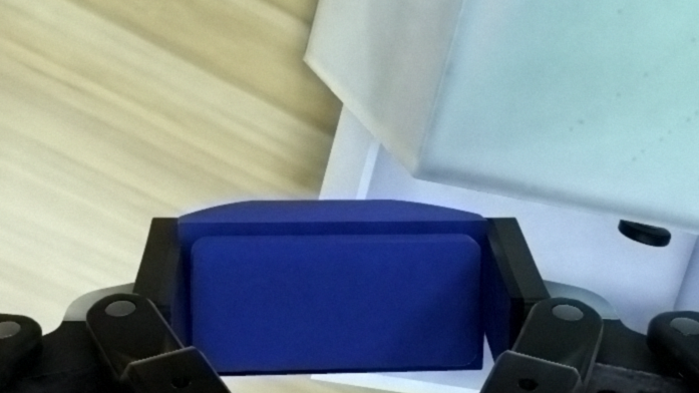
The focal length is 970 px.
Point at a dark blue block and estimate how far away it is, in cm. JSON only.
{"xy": [333, 312], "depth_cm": 19.5}
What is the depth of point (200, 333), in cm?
19.3
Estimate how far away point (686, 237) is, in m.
0.373
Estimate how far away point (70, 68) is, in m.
0.382
